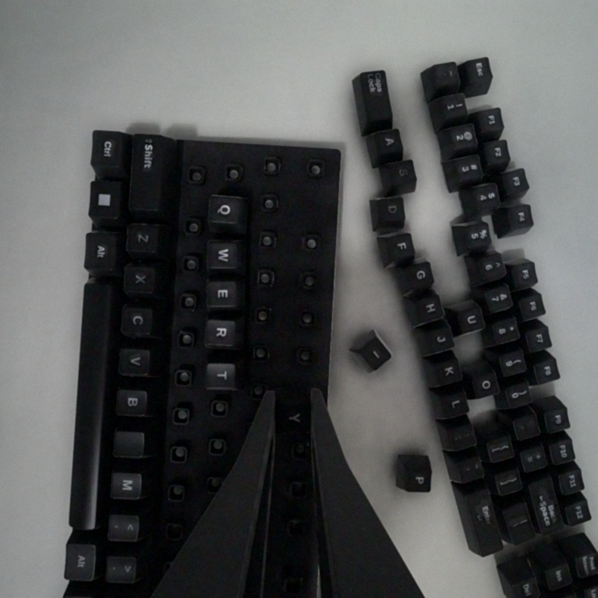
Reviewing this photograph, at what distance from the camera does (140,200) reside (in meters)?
0.136

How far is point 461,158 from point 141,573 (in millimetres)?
264

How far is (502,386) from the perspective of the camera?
0.163 meters

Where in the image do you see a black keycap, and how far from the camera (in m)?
(417, 277), 0.158 m

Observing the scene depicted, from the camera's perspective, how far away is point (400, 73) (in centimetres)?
17.3

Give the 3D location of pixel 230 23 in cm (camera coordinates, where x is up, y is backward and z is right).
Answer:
(15.6, -16.5, -3.9)

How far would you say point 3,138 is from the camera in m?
0.155

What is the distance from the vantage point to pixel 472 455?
0.527ft

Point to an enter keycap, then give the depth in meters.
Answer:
(470, 496), 0.159 meters

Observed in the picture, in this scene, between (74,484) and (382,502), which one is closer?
(74,484)

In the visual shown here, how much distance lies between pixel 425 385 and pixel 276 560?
0.399ft

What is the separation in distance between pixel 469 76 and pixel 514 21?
0.206ft

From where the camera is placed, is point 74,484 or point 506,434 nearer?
point 74,484

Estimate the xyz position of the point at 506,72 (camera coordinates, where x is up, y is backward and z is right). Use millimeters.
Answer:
(138, -178, 127)

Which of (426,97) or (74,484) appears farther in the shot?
(426,97)

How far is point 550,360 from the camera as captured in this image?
0.164m

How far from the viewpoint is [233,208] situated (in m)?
0.138

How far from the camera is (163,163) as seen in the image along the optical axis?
0.452 ft

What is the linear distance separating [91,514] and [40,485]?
46 mm
